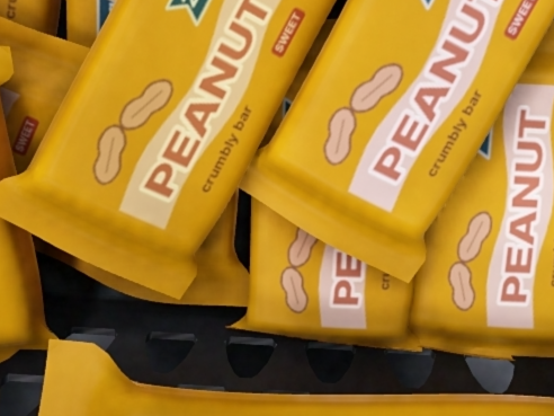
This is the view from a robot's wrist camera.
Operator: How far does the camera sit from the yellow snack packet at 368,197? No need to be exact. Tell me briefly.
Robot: Approximately 16 cm.
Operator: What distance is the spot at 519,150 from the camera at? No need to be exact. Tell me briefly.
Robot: Estimated at 17 cm.
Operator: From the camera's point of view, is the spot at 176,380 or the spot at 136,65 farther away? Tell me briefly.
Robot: The spot at 176,380 is the more distant one.
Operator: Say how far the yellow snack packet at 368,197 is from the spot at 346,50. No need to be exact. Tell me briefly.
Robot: My estimate is 3 cm.
